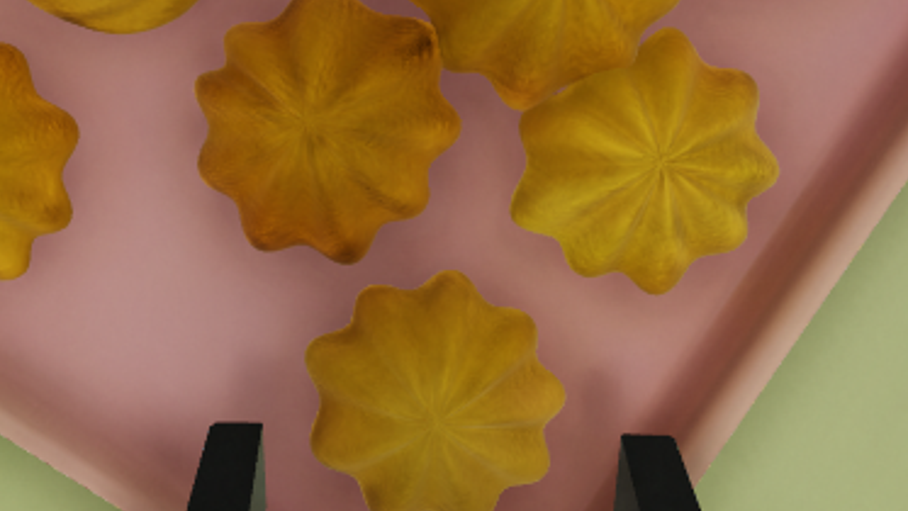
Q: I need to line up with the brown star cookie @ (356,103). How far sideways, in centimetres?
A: 1.3 left
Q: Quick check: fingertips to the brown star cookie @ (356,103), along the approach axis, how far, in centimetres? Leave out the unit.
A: 3.9
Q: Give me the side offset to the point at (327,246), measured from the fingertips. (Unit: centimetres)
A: 1.8 left
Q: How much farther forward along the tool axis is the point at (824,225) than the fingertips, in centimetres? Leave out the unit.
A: 4.3
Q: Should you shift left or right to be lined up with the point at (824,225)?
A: right
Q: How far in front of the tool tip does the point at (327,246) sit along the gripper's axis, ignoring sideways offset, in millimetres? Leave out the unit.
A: 38
